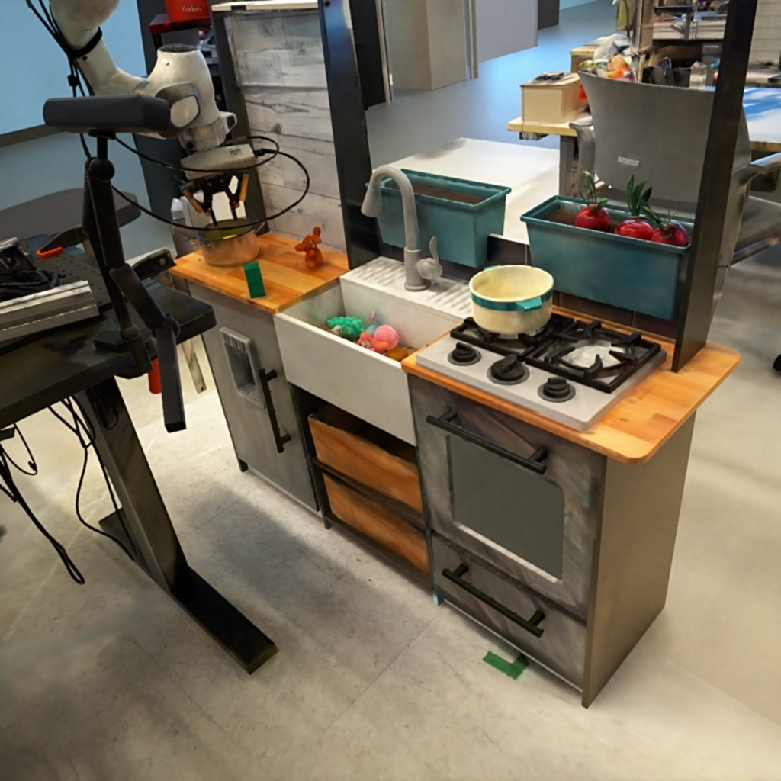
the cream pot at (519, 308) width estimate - 117mm
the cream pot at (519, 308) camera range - 978mm
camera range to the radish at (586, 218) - 1013mm
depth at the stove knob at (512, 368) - 958mm
